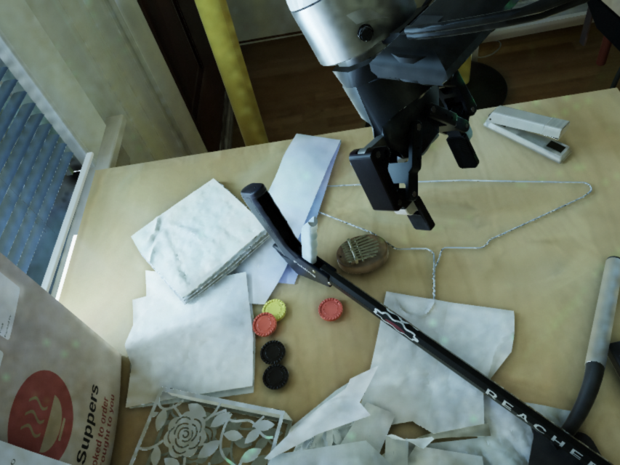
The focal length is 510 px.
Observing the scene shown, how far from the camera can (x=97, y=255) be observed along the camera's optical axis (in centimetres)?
79.3

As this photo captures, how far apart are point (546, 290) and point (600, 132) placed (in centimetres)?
30.5

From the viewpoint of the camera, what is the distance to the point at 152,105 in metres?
1.325

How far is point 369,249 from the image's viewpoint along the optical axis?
68.2cm

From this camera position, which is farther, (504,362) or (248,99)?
(248,99)

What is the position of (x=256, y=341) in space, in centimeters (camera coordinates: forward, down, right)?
(65.8, 14.0, -6.9)

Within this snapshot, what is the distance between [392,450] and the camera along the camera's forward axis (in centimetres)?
51.8

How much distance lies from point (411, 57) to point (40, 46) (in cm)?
76.7

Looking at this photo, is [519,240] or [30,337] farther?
[519,240]

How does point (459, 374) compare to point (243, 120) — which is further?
point (243, 120)

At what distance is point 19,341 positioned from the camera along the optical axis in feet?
1.594

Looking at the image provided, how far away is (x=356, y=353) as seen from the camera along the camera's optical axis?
2.045 ft

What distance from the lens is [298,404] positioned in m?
0.599

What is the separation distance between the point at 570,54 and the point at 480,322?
1.826m

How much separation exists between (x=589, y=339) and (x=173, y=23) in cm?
151.2

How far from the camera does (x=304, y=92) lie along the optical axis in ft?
7.020

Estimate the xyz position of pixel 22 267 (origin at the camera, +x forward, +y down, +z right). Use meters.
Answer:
(0.773, 0.051, -0.425)
